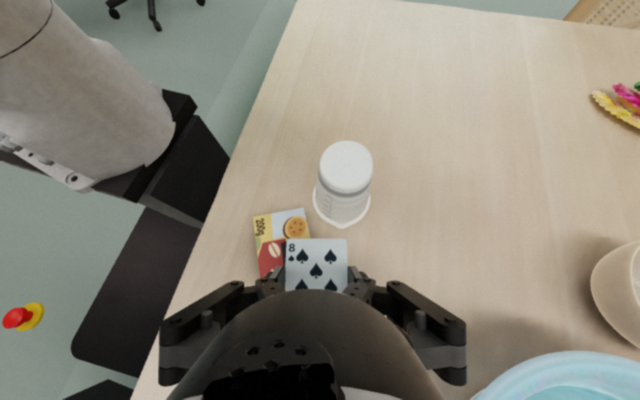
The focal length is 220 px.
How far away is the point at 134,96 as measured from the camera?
10.17 inches

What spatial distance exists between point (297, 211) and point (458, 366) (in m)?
0.19

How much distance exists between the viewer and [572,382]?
0.16 metres

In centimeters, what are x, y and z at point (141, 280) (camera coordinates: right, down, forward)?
(-64.0, 28.8, 78.6)

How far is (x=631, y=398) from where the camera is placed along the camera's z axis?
16.3 cm

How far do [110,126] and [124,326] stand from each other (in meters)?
0.82

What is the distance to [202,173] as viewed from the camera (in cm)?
38.8

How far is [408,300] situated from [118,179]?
1.152 ft

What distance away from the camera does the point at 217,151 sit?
0.41m

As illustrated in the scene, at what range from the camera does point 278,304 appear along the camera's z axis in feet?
0.20

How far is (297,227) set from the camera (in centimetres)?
25.1

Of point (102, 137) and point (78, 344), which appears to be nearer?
point (102, 137)

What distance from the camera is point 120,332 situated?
0.73m

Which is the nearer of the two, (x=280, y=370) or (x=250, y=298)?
(x=280, y=370)

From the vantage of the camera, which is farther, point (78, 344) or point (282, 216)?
point (78, 344)

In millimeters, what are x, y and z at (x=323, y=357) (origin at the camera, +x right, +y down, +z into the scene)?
(0, 11, 15)

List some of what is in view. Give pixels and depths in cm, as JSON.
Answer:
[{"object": "colourful feather shuttlecock", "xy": [636, 122], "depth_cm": 31.8}]

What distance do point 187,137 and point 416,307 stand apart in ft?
1.20
